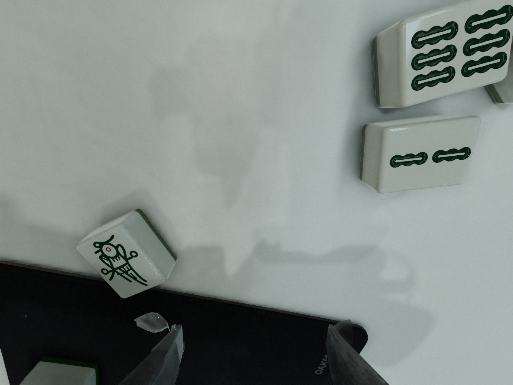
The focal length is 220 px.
Would you need to slide right to line up with the white mahjong tile seen at <425, 48>? True or false? -> true
Please report the distance between the lens and the white mahjong tile seen at <425, 48>. I need it in cm. No need to be exact. Spell it out. -> nine centimetres
What distance along the pointing axis separates the jaws from the point at <40, 303> in cm? No need to be exact. Spell it out. -> five centimetres
What's the left-right and up-down distance between where the gripper is pointing and the point at <187, 73> in cm? No need to be exact. Spell it out. -> left three centimetres / up eleven centimetres
What's the distance from the claw tips to the point at <214, 293> in cm? No need to be exact. Spell it out. -> eight centimetres
Forward distance along the approach axis, fingertips to the point at <187, 73> in cm? No need to be exact. Spell it out. -> six centimetres
